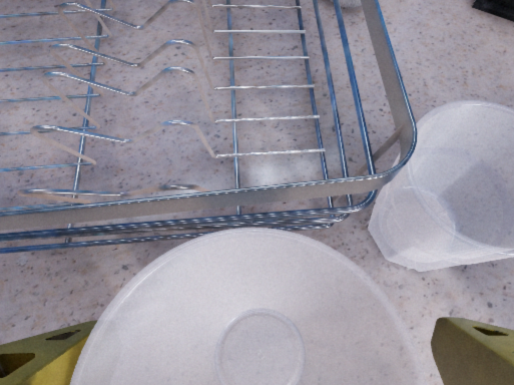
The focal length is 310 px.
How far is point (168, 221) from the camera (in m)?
0.145
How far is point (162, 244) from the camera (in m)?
0.227
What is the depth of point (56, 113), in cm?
26.4
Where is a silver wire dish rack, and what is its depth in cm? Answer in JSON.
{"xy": [369, 3], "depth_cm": 16.4}
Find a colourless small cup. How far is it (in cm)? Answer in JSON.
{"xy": [481, 182], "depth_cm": 20.0}
